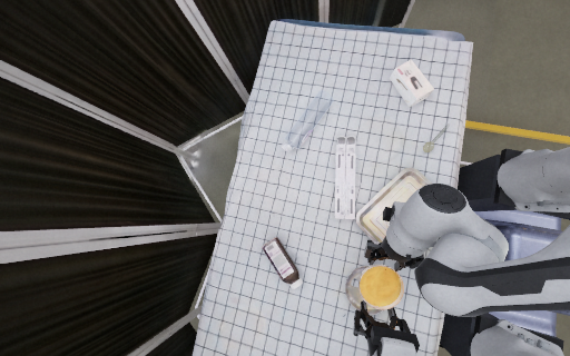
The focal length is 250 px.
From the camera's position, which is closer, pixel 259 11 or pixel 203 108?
pixel 259 11

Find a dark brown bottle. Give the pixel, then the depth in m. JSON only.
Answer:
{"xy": [275, 245], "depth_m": 0.807}

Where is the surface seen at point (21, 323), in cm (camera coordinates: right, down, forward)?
(-55.9, 30.9, 54.0)

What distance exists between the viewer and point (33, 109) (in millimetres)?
760

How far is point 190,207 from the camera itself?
1.273 metres

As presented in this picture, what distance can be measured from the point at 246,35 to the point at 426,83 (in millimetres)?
714

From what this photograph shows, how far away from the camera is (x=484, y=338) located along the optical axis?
0.690 meters

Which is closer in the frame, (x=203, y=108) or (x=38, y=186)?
(x=38, y=186)

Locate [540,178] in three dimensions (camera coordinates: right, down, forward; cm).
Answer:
(64.3, 0.1, 63.9)

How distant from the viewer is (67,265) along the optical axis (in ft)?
1.968

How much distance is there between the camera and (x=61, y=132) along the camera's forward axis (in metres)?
0.799

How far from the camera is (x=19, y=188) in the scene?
0.556m

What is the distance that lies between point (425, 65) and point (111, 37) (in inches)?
40.24

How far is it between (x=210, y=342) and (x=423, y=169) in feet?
2.907

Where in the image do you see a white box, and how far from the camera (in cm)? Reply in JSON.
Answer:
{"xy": [419, 88], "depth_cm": 80.1}

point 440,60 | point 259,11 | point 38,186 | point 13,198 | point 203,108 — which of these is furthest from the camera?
point 203,108

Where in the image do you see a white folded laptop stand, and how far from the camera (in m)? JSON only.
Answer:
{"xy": [344, 203], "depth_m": 0.817}

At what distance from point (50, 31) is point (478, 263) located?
3.723 ft

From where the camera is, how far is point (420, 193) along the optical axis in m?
0.457

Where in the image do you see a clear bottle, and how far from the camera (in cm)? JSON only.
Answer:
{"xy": [318, 112], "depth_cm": 83.7}

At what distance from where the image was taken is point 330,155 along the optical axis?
2.841 ft
